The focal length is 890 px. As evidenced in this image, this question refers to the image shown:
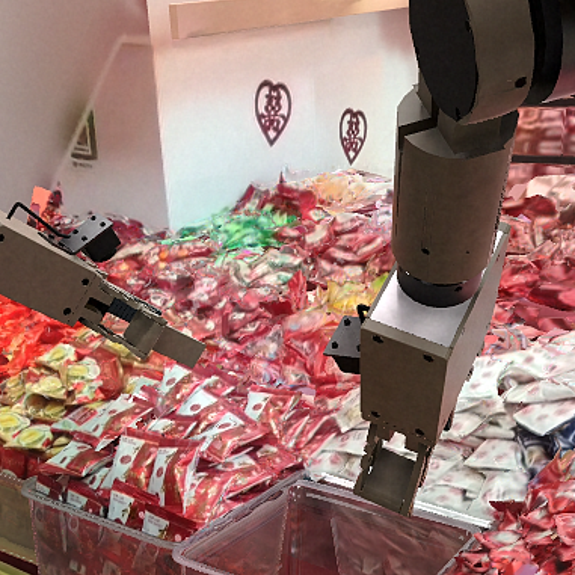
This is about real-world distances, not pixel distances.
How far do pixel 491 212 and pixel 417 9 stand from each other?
0.081m

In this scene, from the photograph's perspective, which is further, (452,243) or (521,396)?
(521,396)

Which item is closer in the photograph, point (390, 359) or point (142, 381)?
point (390, 359)

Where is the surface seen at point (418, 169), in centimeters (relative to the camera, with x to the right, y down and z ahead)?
(4.7, -4.2, 32.3)

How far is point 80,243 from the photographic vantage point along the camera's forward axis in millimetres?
611

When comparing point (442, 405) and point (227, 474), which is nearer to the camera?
point (442, 405)

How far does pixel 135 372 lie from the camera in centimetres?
98.3

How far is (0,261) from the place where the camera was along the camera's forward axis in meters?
0.548

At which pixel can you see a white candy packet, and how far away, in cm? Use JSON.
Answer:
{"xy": [492, 448], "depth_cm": 84.6}

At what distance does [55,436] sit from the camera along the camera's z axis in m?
0.901

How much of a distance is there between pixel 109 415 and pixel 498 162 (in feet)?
1.970

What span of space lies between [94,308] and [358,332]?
8.89 inches

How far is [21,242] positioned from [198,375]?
1.222ft

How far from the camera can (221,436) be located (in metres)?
0.814

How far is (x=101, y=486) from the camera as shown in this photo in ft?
2.581

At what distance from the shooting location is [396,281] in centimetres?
39.7

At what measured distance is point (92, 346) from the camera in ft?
3.502

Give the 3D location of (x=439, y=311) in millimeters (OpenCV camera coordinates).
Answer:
(66, 10, 385)

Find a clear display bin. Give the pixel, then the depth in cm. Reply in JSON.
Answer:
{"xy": [91, 554], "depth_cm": 77.7}
